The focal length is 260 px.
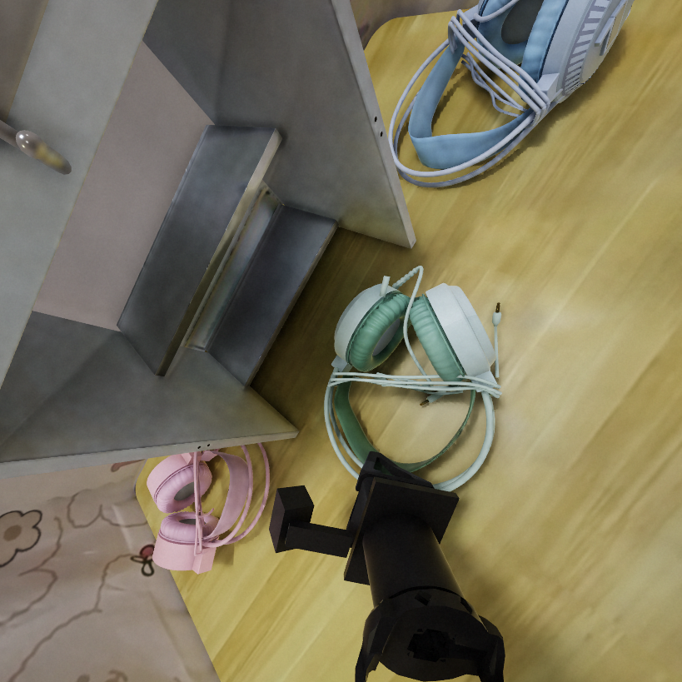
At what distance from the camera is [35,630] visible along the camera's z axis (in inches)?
9.77

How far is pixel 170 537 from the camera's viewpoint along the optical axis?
12.22 inches

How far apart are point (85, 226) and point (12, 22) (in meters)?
0.330

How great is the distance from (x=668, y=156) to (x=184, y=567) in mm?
704

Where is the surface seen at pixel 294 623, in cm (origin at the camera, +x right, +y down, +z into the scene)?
(-6.8, 38.2, 30.3)

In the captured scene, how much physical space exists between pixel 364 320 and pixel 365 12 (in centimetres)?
55.1

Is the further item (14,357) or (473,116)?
(473,116)

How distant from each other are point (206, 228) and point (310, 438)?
30.1 cm

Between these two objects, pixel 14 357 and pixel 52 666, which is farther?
pixel 52 666

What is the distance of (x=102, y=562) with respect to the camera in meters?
0.352

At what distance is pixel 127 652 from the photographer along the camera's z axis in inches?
11.14

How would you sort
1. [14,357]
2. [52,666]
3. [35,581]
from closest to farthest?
[14,357], [52,666], [35,581]

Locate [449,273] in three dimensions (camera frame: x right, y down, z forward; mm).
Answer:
(123, -75, 357)

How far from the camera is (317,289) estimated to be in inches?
16.84

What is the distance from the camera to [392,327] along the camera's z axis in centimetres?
31.5

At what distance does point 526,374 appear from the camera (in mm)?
298

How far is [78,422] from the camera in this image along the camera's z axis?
159 mm
